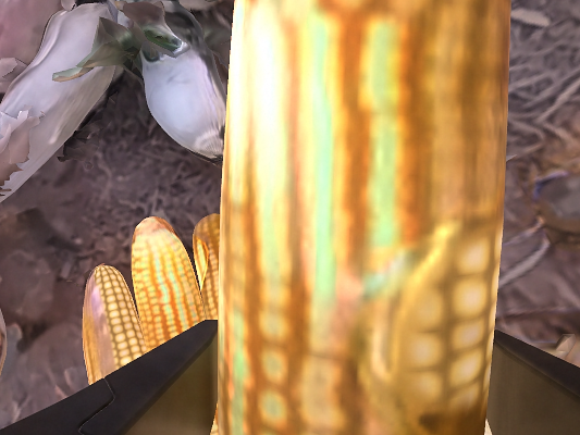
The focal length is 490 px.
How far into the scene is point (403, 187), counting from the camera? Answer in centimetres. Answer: 7 centimetres.
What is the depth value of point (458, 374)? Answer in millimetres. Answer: 78 millimetres.
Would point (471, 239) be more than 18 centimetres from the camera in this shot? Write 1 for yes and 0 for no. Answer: 0
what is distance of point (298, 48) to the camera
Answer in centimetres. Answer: 7 centimetres.
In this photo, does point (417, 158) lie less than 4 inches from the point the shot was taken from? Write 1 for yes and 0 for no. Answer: 1
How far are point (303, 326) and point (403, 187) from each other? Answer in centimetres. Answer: 3 centimetres.
